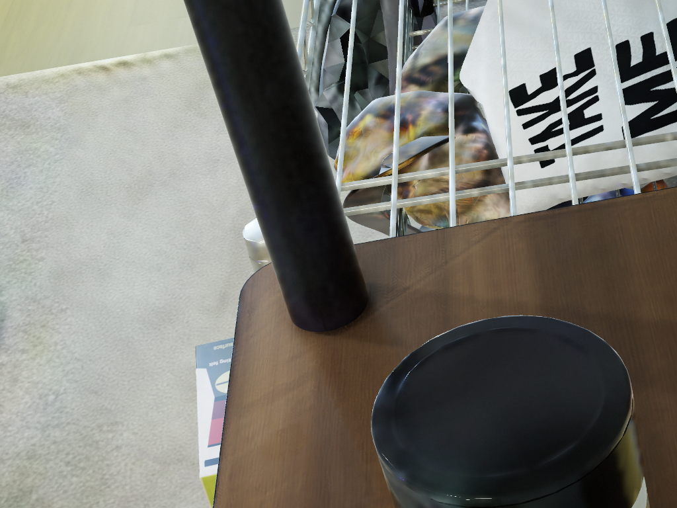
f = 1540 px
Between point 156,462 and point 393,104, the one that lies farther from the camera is point 156,462.
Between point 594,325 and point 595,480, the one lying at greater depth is point 594,325.
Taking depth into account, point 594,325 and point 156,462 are 1.65 m apart.
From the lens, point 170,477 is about 2.07 m away.
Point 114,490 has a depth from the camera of 2.07 m.
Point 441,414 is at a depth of 0.32 m.
